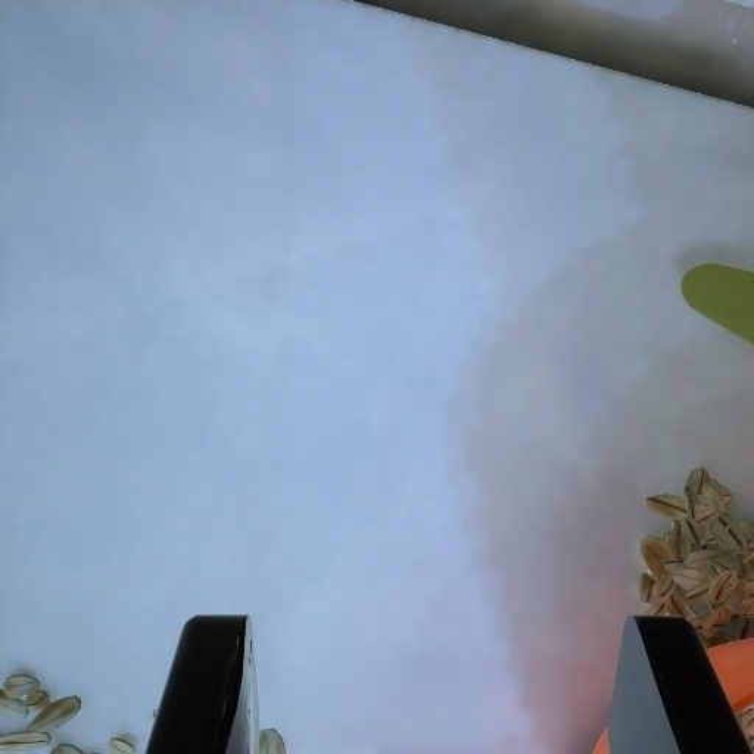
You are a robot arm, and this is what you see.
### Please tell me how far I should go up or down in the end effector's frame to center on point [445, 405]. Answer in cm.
The up/down move of the end effector in its own frame that lines it up with point [445, 405] is 2.7 cm down.

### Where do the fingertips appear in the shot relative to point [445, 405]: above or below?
The fingertips appear below point [445, 405] in the shot.

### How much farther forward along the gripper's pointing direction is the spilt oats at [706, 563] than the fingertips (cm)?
Around 9.7 cm forward.

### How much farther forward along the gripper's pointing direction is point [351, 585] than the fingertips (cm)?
Around 9.2 cm forward.

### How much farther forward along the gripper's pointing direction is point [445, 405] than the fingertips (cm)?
Around 11.3 cm forward.

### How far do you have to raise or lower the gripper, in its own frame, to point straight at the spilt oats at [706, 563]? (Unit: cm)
Shift 6.2 cm down.

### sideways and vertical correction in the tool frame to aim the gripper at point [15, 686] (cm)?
It's 9.1 cm to the left and 8.1 cm down in the gripper's frame.

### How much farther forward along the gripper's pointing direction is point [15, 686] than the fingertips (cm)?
Around 7.7 cm forward.

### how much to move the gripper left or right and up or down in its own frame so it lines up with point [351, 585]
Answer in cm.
The in-plane displacement from the gripper axis to point [351, 585] amounts to 1.3 cm to the left and 6.4 cm down.

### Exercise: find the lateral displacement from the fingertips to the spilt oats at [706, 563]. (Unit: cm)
Close to 7.4 cm to the right.

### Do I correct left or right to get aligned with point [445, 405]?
Right.

